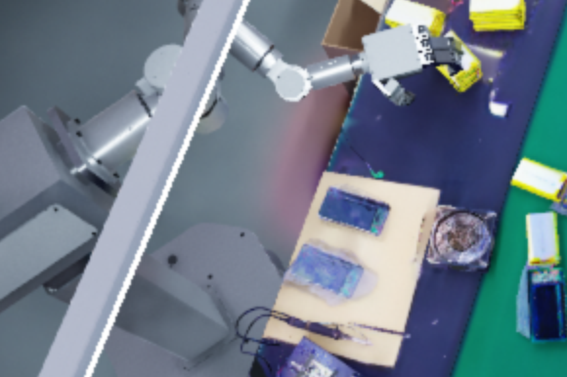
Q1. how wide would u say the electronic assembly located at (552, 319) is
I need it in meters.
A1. Somewhere near 0.08 meters.

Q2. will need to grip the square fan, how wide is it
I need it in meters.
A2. Close to 0.13 meters.

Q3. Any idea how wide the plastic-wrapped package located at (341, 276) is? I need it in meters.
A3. About 0.12 meters, judging by the image.

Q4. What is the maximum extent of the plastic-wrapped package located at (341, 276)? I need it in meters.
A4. I'd say 0.18 meters.

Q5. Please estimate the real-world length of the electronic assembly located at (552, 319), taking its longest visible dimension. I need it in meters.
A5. 0.27 meters, roughly.

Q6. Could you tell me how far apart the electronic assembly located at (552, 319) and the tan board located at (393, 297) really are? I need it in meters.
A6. It's about 0.33 meters.

